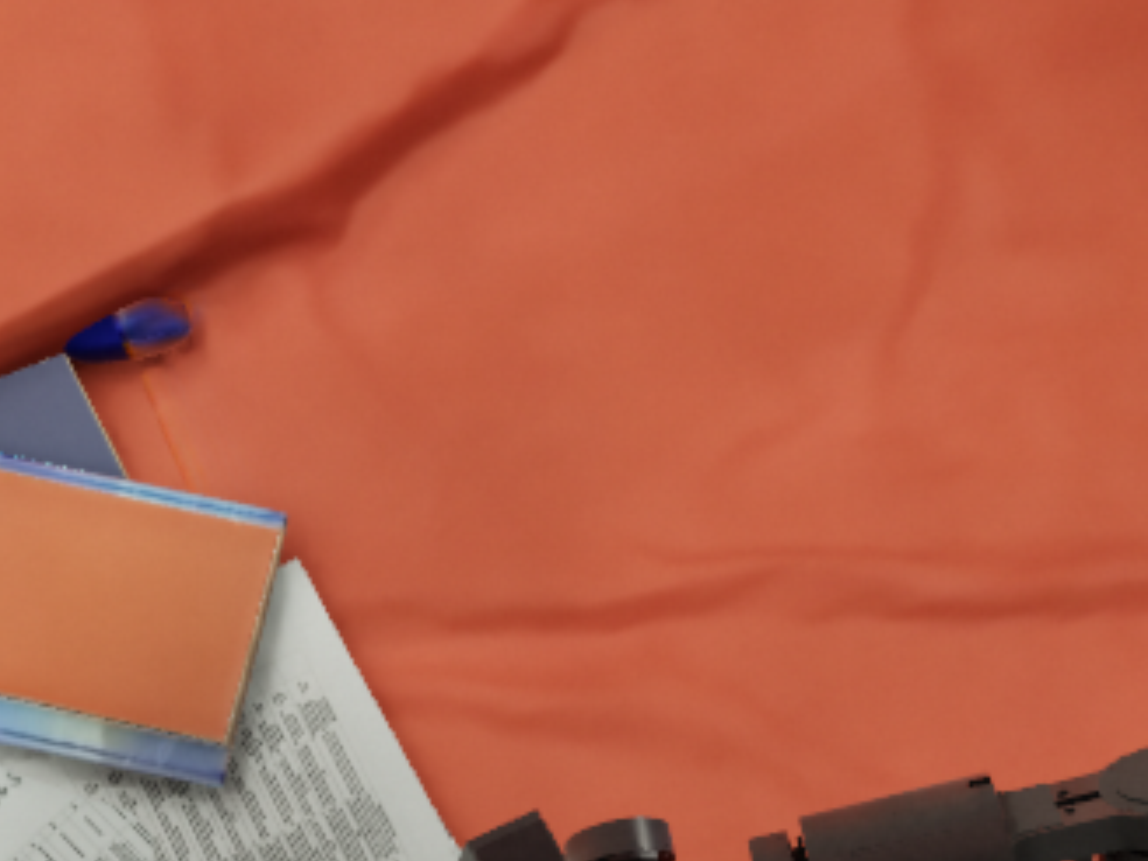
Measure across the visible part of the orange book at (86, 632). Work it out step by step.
Actual size ≈ 13.9 cm
Edges: (70, 709), (116, 493)
Size in the image = √((116 − 70)² + (709 − 493)²) = 221 px
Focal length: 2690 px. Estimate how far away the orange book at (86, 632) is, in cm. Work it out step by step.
Distance = focal length × actual size / size in the image = 2690 × 13.9 / 221 = 169.2 cm
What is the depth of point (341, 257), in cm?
177.6
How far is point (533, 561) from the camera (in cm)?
168.7
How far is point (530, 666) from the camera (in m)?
1.657
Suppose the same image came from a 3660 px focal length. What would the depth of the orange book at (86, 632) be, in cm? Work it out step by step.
Distance = focal length × actual size / size in the image = 3660 × 13.9 / 221 = 230.2 cm
